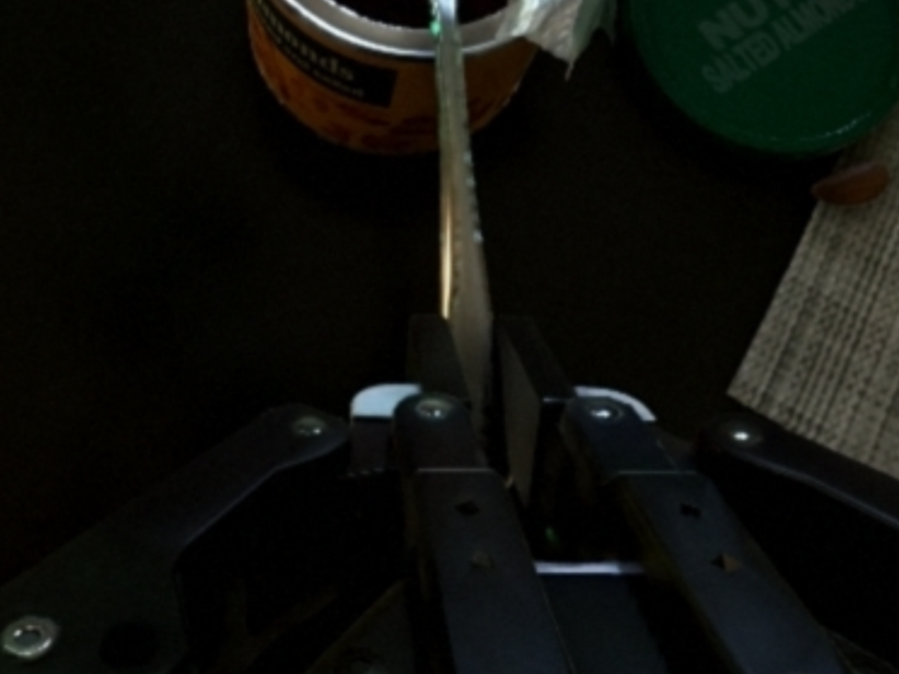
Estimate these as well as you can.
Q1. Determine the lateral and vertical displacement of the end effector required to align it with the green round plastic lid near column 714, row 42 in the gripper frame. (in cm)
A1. right by 8.8 centimetres / up by 5.3 centimetres

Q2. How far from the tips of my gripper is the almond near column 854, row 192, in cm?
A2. 14.5 centimetres

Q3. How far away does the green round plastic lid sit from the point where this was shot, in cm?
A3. 25.2 centimetres

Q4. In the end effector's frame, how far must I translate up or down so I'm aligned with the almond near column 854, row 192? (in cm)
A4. up by 1.4 centimetres

